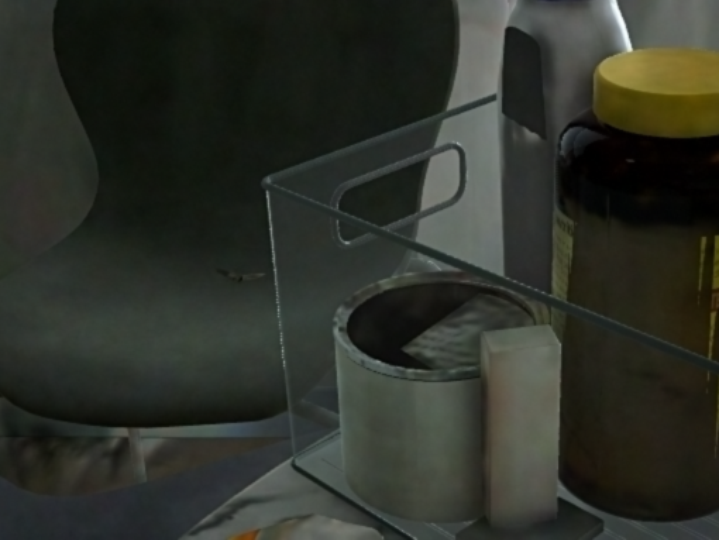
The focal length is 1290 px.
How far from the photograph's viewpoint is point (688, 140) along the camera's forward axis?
16.66 inches

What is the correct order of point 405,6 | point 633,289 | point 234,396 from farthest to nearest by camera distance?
point 405,6, point 234,396, point 633,289

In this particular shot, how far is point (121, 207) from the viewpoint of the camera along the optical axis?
4.651 feet

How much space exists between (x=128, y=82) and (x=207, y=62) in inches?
3.49

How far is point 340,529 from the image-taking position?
38.6 cm

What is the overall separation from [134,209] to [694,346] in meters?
1.048

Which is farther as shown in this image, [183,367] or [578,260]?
[183,367]

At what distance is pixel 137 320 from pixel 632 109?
891 millimetres

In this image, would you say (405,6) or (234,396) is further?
(405,6)

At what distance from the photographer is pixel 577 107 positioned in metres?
0.481

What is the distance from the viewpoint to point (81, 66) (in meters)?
1.393

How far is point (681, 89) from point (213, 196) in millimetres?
1047

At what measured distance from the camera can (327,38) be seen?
1.369 m

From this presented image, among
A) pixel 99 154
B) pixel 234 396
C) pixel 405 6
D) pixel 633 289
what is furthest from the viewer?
pixel 99 154

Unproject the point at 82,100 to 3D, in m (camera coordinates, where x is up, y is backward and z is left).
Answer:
(0.183, -1.404, 0.300)

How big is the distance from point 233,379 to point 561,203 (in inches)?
27.57

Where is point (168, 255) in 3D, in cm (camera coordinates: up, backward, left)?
(1.5, -138.8, 20.5)

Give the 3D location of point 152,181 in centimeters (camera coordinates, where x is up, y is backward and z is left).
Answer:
(9.8, -143.1, 22.8)

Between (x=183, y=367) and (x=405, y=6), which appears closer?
(x=183, y=367)

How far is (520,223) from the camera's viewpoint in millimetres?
534

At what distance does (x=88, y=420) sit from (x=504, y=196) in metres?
0.691

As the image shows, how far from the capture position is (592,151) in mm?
432

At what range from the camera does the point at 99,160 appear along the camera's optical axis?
142.3cm
